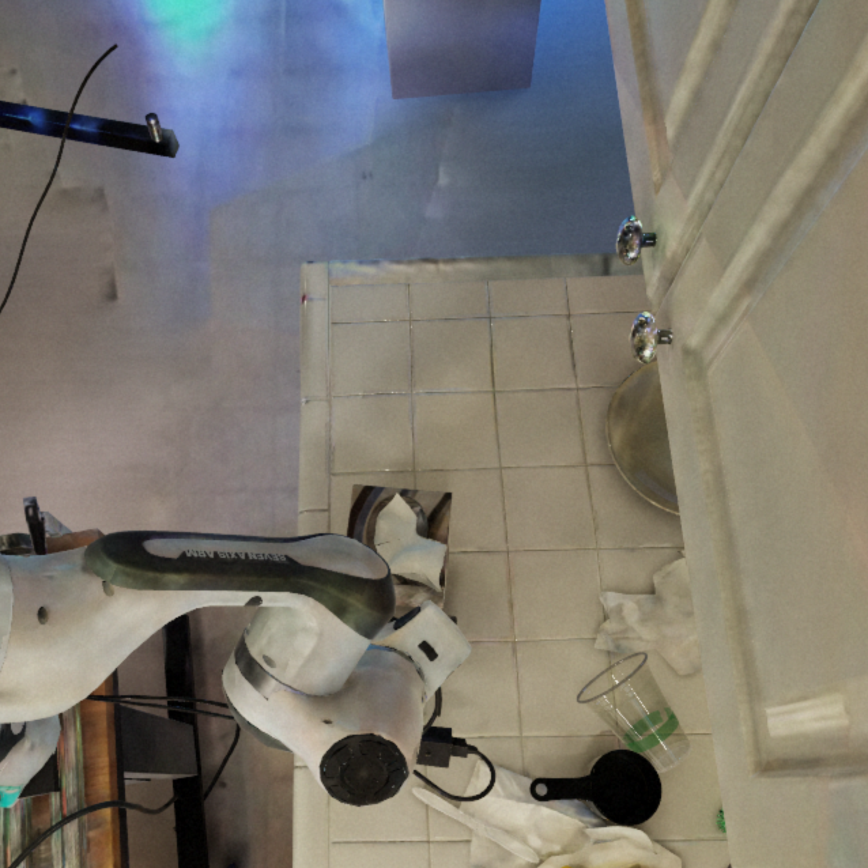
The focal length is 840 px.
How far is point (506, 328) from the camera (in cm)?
115.6
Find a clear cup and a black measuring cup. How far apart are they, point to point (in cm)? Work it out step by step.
Clear cup: at (653, 732), depth ≈ 90.6 cm
Black measuring cup: at (625, 802), depth ≈ 94.2 cm
Offset in the image plane ≈ 9.1 cm
Depth offset = 94.2 − 90.6 = 3.6 cm
Distance = √(offset in the image plane² + depth offset²) = √(9.1² + 3.6²) = 9.8 cm
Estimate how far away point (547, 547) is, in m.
1.049
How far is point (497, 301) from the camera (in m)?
1.171
